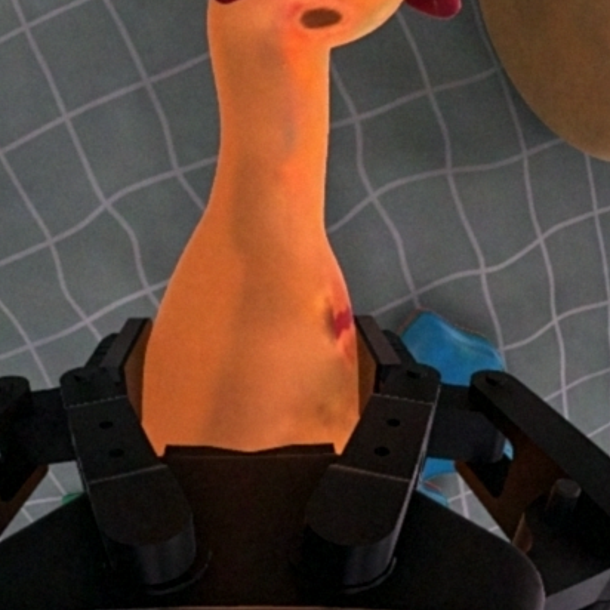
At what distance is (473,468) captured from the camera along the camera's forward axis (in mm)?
111

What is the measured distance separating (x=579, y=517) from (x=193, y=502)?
65 mm

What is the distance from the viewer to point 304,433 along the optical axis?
0.124 metres

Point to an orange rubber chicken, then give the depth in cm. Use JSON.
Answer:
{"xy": [255, 308], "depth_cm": 11.9}

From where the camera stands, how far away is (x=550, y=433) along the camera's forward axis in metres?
0.090

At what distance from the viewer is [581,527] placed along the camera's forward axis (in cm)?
7.3

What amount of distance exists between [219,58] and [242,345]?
0.070 m

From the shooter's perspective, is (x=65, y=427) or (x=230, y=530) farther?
(x=65, y=427)

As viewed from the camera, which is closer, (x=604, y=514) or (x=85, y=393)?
(x=604, y=514)

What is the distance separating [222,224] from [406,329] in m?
0.141

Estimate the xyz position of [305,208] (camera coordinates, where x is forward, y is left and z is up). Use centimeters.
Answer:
(12.4, 0.0, 2.4)

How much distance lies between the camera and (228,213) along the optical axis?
122 mm

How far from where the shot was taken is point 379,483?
0.220 feet

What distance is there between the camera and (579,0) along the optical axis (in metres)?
0.127

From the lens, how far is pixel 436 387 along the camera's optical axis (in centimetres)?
10.8

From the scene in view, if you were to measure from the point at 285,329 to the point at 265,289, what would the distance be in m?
0.011

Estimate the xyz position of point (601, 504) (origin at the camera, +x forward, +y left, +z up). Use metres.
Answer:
(0.069, -0.049, -0.032)

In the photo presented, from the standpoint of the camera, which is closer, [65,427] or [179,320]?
[65,427]
